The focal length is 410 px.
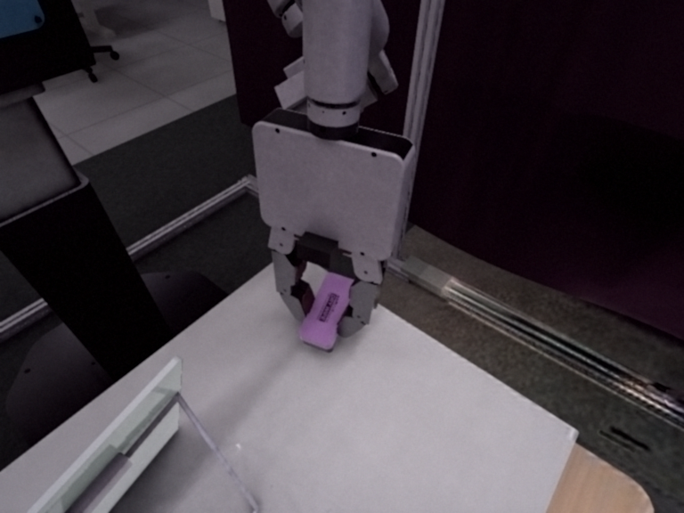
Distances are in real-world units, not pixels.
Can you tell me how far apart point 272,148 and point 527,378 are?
115.3cm

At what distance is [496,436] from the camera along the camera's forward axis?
500 millimetres

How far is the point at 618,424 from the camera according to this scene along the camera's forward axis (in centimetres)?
114.1

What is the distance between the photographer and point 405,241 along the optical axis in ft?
5.350

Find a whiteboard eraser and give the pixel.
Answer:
(324, 312)

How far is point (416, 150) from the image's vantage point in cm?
119.0

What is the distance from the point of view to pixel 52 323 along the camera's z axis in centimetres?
134.8

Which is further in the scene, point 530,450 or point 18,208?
point 18,208

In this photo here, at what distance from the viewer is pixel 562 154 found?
1.156m

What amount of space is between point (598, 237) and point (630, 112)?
0.391 metres

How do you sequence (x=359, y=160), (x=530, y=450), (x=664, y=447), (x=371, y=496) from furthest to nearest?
(x=664, y=447)
(x=530, y=450)
(x=371, y=496)
(x=359, y=160)

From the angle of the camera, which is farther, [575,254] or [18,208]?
[575,254]

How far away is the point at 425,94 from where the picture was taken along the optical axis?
1.074 m

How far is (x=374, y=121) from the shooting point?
1.535 metres

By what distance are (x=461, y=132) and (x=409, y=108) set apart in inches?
11.78

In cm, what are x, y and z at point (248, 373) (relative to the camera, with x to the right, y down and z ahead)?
(-12.7, 16.0, 55.5)

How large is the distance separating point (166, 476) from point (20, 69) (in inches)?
19.42

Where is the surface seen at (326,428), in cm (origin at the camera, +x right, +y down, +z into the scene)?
(-1.9, 21.5, 50.5)
